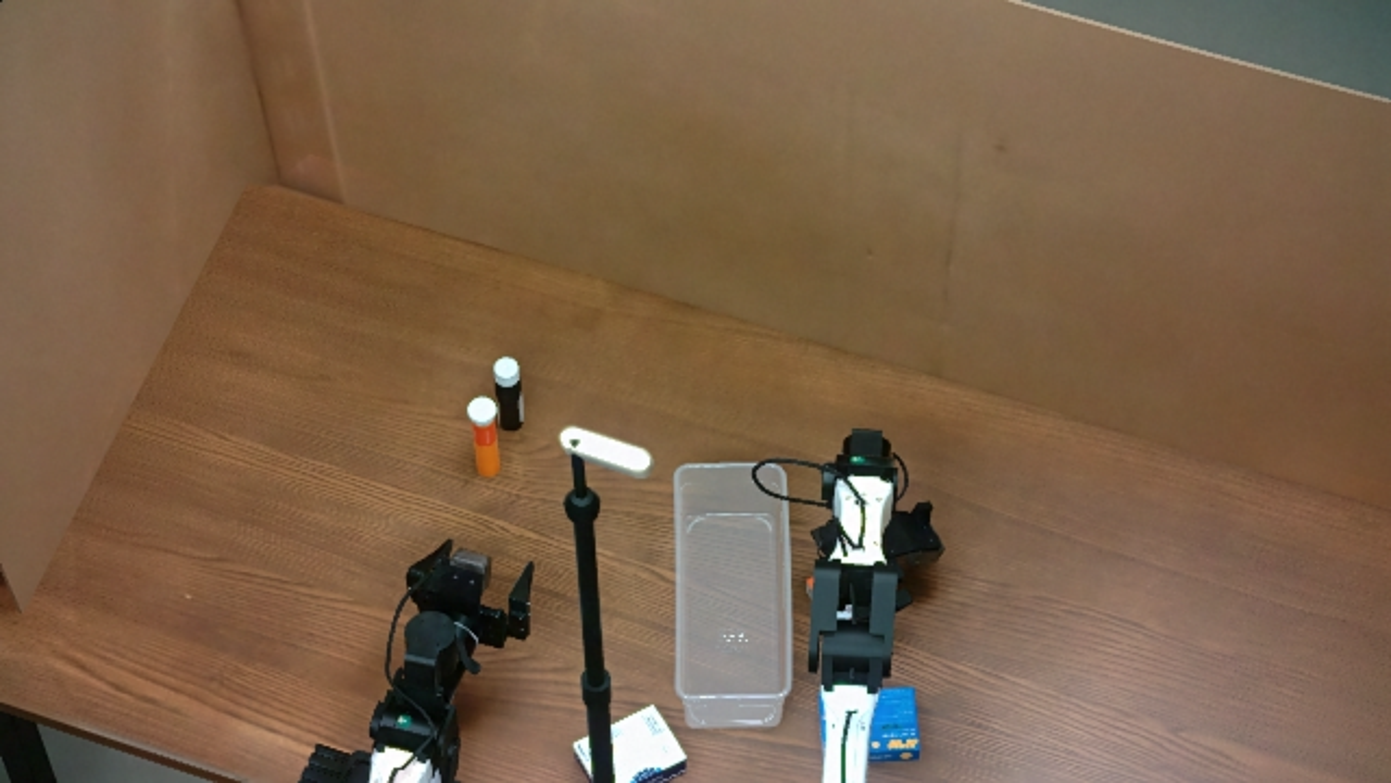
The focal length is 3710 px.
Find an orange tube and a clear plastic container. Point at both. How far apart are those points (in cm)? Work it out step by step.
Orange tube: at (492, 464), depth ≈ 450.8 cm
Clear plastic container: at (727, 542), depth ≈ 447.4 cm
Difference in the image plane ≈ 30.0 cm
Depth difference = 450.8 − 447.4 = 3.4 cm
Total distance = √(difference in the image plane² + depth difference²) = √(30.0² + 3.4²) = 30.2 cm
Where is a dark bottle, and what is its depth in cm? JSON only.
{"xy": [509, 401], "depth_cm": 450.8}
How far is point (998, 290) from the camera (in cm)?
439.0
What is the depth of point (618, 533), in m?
4.487
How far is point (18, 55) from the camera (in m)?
4.030
